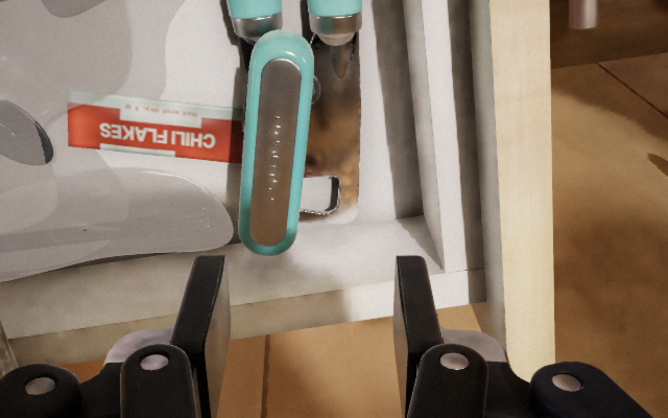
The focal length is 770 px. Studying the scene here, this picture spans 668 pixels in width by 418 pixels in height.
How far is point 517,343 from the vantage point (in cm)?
28.7

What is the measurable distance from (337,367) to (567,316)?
0.509 ft

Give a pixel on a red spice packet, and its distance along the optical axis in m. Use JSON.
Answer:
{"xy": [180, 134], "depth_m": 0.328}

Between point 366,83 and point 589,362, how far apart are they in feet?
0.802

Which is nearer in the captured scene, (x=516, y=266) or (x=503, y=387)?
(x=503, y=387)

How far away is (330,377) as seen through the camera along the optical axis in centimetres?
48.4

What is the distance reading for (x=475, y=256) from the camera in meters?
0.306

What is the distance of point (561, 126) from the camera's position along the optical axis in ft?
2.619

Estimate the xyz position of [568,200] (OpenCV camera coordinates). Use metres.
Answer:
(0.198, -0.007, 0.653)

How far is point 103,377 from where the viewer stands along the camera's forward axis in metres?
0.140

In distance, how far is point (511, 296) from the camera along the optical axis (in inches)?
10.94

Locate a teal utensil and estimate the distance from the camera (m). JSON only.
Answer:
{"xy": [292, 100], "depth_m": 0.281}

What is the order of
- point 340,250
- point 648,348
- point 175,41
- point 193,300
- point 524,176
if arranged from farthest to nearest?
point 648,348 > point 340,250 > point 175,41 > point 524,176 > point 193,300

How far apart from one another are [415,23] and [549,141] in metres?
0.068

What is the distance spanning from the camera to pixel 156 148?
0.331m

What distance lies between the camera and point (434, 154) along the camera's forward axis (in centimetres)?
28.6

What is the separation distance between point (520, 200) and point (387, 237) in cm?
9.1

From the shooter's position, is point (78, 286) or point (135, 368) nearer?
point (135, 368)

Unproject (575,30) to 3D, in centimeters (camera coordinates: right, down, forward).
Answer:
(33.0, -24.3, 105.5)
